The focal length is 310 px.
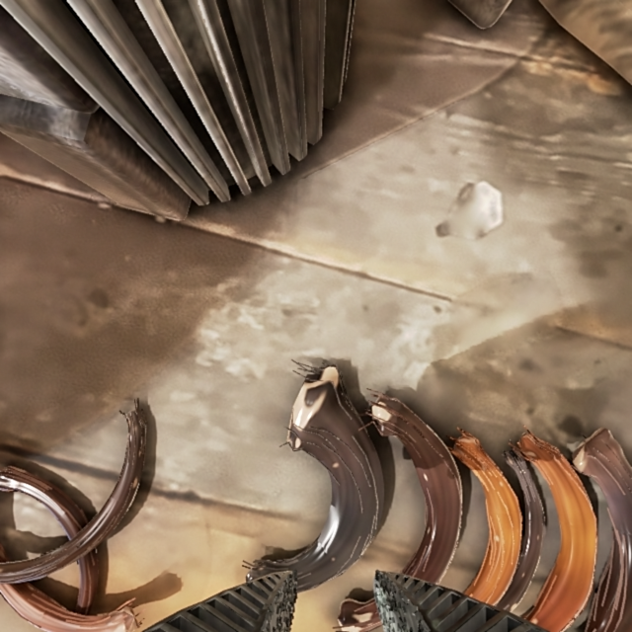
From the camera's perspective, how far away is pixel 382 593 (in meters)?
0.08

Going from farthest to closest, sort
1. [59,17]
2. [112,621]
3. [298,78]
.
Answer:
[112,621] → [298,78] → [59,17]

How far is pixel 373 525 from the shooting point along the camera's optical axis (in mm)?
126

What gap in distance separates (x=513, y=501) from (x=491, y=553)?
24 millimetres

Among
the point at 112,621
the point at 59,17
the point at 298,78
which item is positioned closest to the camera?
the point at 59,17

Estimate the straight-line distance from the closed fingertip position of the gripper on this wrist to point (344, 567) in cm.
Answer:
4.4

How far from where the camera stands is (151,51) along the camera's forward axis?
71mm

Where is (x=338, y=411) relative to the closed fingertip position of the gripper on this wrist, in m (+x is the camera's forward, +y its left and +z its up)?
(0.034, -0.003, 0.035)

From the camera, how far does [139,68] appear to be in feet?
0.21

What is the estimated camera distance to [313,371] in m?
0.13

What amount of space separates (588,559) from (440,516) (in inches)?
2.45

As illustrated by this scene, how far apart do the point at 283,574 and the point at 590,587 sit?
134mm

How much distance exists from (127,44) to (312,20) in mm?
47

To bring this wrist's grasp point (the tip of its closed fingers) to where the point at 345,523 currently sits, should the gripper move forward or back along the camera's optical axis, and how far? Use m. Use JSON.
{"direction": "forward", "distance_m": 0.032}

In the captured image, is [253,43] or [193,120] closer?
[253,43]

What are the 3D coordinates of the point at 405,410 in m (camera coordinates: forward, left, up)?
(0.128, -0.037, -0.039)

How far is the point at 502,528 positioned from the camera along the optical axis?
0.416 feet

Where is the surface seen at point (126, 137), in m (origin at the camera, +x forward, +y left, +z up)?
(0.091, 0.056, 0.053)

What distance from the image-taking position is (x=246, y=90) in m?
0.09

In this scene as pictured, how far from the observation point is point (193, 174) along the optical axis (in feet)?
0.39

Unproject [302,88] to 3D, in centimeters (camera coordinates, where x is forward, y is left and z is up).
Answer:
(9.4, 0.4, 7.0)

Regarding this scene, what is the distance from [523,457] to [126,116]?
184 mm

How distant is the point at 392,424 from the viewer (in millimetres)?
126

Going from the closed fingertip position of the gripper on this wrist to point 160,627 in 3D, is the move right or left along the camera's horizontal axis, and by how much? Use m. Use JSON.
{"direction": "left", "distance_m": 0.036}

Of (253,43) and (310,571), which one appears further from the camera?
(310,571)

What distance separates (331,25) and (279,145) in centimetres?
3.9
